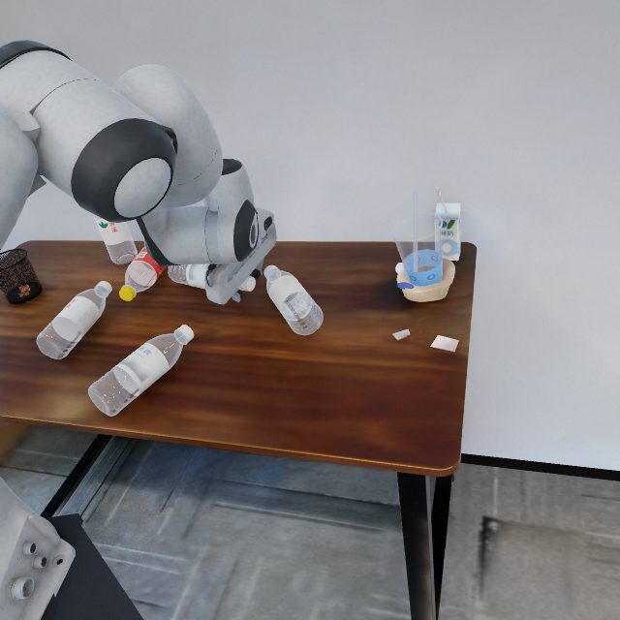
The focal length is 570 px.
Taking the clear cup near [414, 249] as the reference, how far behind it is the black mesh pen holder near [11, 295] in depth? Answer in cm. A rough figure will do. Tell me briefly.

About 32 centimetres.

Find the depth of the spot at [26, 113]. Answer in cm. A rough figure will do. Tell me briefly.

Somewhere near 51 centimetres.

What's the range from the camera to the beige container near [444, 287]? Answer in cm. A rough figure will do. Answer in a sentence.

That's 105 centimetres.

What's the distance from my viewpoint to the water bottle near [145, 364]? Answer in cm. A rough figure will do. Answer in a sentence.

That's 97 centimetres.

